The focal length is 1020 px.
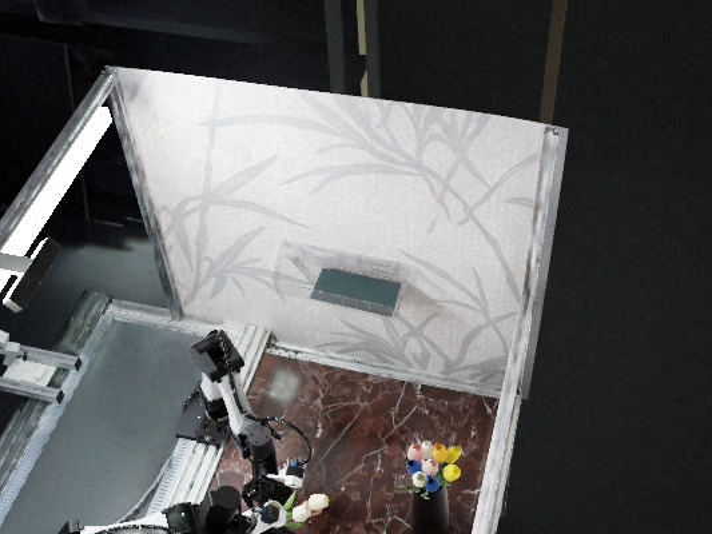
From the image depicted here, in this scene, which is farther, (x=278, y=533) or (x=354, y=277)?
(x=354, y=277)

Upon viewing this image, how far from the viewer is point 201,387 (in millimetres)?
2679

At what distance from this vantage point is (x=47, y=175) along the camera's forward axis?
7.077 feet

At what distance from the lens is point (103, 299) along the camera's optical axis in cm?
312.7

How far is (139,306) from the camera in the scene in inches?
121.92

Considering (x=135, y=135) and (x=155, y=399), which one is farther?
(x=155, y=399)

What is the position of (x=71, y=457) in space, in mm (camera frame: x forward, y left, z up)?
(2761, 770, -515)

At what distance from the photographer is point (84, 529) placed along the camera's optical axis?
6.910 feet

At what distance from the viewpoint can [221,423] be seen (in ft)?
9.10

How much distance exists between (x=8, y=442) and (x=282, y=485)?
0.85 m

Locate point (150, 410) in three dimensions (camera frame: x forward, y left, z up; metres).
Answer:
(2.851, 0.574, -0.401)

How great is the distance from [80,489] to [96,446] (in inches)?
5.19

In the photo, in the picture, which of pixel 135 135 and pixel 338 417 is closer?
pixel 135 135

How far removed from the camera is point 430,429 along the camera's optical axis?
9.057 ft

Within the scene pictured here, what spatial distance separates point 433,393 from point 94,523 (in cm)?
96.5

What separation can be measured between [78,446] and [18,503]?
21.4cm

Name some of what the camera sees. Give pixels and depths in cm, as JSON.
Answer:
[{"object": "clear plastic tray", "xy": [302, 274], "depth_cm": 271.1}]

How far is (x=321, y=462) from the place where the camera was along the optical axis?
2.71 metres
